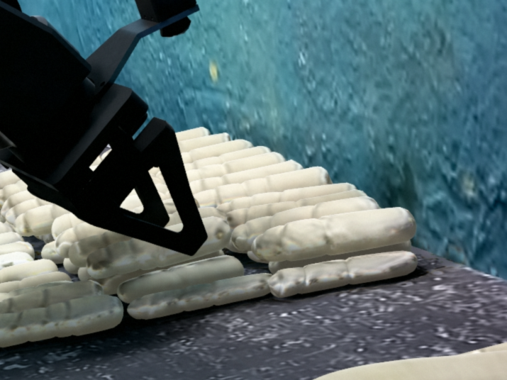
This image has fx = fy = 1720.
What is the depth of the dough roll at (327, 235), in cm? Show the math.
True span ≈ 9.3 cm
Endpoints: (251, 248), (415, 221)
Apparent span = √((415 - 251)² + (248 - 221)²) = 166 px
Distance = focal length × true span / apparent span = 1720 × 9.3 / 166 = 96.4 cm
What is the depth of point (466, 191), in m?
0.968
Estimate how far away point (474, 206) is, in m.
0.964
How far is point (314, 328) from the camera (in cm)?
90.1
